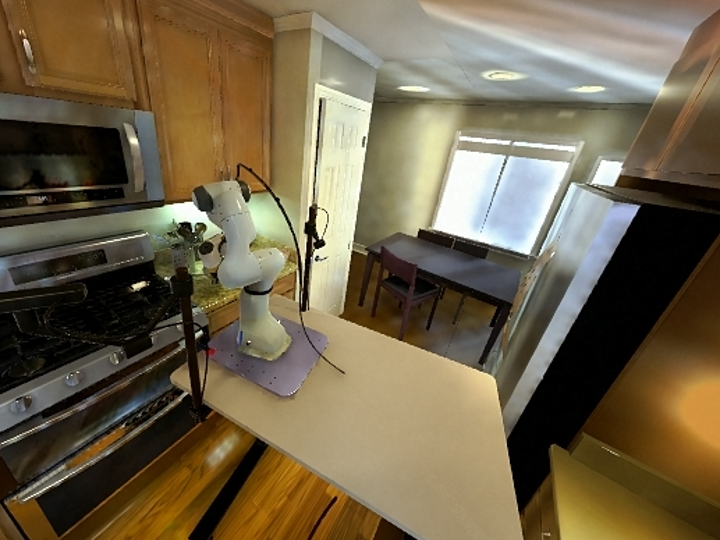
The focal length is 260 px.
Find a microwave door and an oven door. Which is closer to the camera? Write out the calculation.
Microwave door: at (34, 163), depth ≈ 90.0 cm
Oven door: at (145, 382), depth ≈ 115.5 cm
Compare the depths: 90.0 < 115.5
Answer: microwave door
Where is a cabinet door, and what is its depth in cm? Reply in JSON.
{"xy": [64, 6], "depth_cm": 90.8}
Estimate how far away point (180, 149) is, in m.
1.346
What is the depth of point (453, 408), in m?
0.906
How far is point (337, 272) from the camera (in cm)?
250.7
